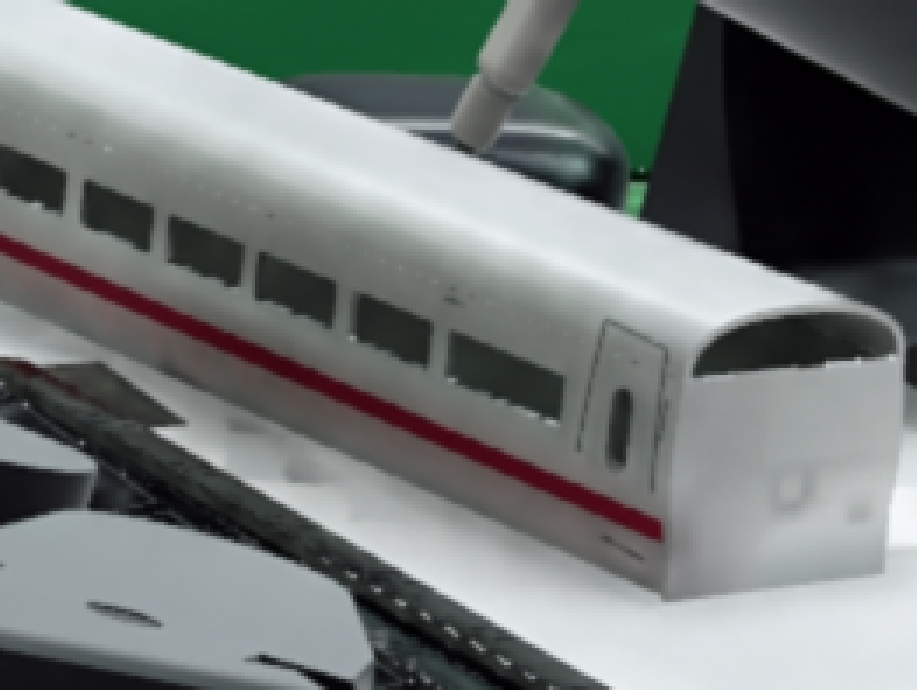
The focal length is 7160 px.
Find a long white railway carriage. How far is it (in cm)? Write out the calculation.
Location: (215, 190)
Endpoints: (172, 377), (282, 84)
Apparent span = √((282 − 172)² + (377 − 84)²) = 313 px
True span ≈ 4.4 cm
Distance = focal length × true span / apparent span = 7160 × 4.4 / 313 = 100.7 cm
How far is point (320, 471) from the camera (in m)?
0.923
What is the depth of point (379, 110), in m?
1.093
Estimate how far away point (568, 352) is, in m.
0.882
